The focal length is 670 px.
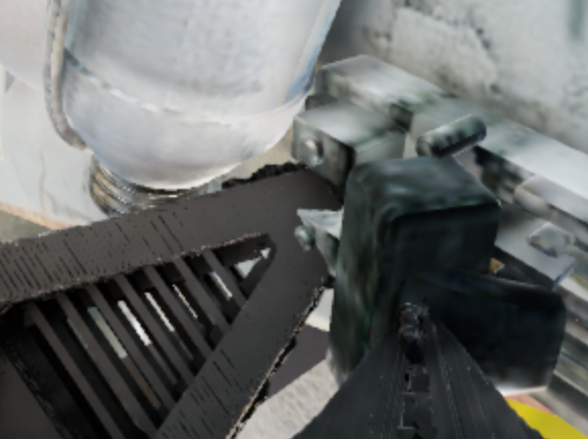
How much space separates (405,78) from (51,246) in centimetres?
6.8

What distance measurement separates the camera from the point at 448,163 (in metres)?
0.094

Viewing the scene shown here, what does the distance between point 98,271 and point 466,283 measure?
2.57 inches

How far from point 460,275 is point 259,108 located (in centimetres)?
5.1

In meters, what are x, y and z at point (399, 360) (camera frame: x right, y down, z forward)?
(0.011, 0.014, 0.069)

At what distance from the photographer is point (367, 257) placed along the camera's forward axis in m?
0.090

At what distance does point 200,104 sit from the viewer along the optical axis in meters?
0.116

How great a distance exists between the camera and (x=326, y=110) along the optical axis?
0.388 feet

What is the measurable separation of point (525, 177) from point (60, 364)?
3.65 inches

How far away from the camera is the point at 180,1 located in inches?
3.99

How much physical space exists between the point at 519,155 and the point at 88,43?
7.2 cm

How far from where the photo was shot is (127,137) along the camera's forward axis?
0.121 m

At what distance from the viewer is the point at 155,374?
12.5cm

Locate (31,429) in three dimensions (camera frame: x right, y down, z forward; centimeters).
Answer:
(-4.1, 3.3, 12.2)

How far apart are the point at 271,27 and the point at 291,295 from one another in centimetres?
4.7

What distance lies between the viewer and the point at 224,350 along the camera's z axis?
0.122 meters

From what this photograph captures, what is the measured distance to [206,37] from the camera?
0.347 ft

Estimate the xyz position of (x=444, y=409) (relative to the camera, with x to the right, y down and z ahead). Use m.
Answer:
(0.012, 0.015, 0.055)
